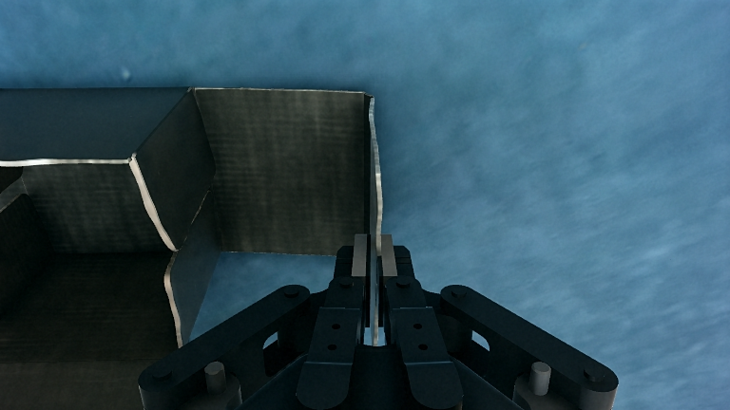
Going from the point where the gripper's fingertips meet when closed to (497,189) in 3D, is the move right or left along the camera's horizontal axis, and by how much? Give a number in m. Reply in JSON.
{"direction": "right", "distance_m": 0.073}

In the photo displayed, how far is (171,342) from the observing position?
0.237 meters

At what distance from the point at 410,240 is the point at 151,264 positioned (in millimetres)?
152

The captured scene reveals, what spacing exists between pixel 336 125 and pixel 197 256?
0.097 meters

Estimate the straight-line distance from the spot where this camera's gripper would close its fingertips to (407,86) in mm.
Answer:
98

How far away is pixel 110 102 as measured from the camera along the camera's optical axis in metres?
0.231

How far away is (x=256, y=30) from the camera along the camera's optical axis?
24.1 cm

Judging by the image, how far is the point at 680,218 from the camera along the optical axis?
0.304 metres

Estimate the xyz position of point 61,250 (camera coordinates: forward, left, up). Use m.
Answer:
(0.298, 0.180, -0.027)

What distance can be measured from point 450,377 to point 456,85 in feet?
0.571

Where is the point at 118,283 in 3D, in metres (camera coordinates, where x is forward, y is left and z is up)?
(0.277, 0.136, -0.043)

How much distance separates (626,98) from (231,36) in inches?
8.06

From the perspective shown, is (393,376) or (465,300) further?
(465,300)

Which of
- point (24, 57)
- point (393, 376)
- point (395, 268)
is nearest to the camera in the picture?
point (393, 376)

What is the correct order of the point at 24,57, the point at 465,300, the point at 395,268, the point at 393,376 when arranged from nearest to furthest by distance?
the point at 393,376 → the point at 465,300 → the point at 395,268 → the point at 24,57

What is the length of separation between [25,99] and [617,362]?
40.2 cm

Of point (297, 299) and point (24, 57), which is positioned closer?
point (297, 299)

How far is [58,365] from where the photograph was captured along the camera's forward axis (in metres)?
0.225

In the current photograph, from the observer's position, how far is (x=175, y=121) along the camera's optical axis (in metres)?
0.223

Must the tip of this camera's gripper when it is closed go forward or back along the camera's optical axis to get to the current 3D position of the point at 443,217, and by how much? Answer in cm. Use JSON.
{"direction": "forward", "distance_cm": 8.8}

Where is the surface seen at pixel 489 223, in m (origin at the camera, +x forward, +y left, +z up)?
(0.301, -0.074, -0.011)

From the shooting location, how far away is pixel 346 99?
24.8cm

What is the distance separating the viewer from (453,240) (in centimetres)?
30.7

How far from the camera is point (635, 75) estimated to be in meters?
0.258

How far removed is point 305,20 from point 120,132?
9.9 centimetres

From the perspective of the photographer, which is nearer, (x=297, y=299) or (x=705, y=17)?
(x=297, y=299)

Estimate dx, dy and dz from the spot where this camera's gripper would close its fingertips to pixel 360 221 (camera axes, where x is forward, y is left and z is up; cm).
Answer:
(7.3, 0.6, 1.4)
